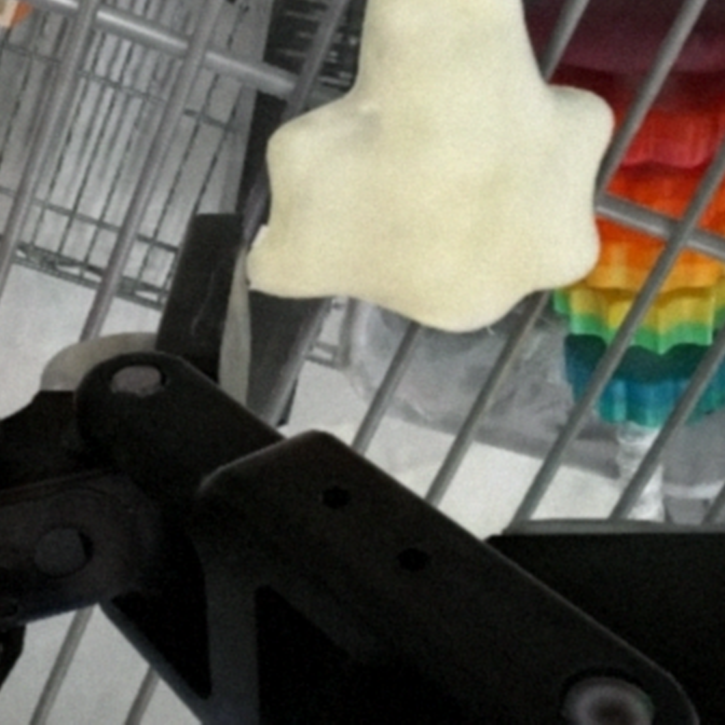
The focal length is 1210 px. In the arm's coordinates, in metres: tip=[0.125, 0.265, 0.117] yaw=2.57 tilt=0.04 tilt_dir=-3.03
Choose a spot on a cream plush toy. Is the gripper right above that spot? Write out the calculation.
Cream plush toy: at (408, 225)
Where the gripper would land: (510, 167)
Gap right in the picture ≈ -0.016 m
Gap up in the picture ≈ -0.008 m
Picture right, in the arm's axes = (cos(yaw), sin(yaw)) = (cos(2.57), sin(2.57)) = (-0.841, 0.541)
Picture up, in the arm's axes = (-sin(yaw), cos(yaw)) = (-0.541, -0.841)
Move = gap right × picture right + gap up × picture up = -0.016 × (-0.841, 0.541) + (-0.008) × (-0.541, -0.841) = (0.018, -0.002) m
Goal = tip + move = (0.125, 0.265) + (0.018, -0.002) = (0.143, 0.263) m
Distance to move = √(0.018² + (-0.002)²) = 0.018 m
Lined up (within 0.02 m)? 0.018 < 0.02, so yes
